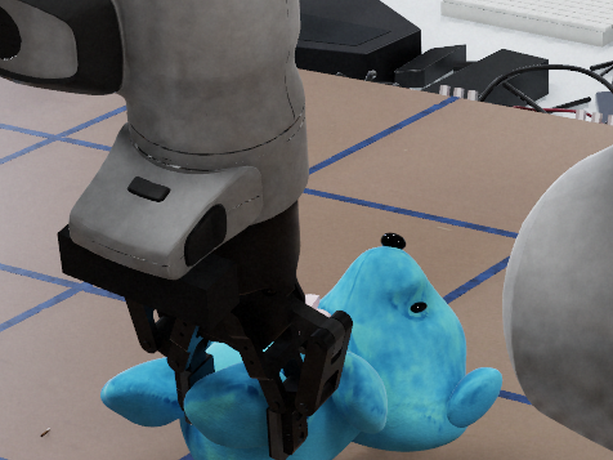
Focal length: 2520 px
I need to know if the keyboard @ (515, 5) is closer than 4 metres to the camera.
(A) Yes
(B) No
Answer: A
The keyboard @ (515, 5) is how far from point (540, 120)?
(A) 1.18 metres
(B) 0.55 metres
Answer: B
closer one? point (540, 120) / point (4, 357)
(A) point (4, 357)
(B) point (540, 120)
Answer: A
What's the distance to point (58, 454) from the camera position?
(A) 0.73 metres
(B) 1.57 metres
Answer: B
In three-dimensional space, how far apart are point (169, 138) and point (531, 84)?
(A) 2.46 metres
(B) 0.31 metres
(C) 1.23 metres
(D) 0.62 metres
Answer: C
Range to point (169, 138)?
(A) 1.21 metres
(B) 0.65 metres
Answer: A
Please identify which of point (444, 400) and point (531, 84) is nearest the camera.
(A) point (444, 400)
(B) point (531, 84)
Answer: A
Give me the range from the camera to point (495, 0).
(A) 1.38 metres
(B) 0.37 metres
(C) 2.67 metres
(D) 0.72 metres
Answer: C
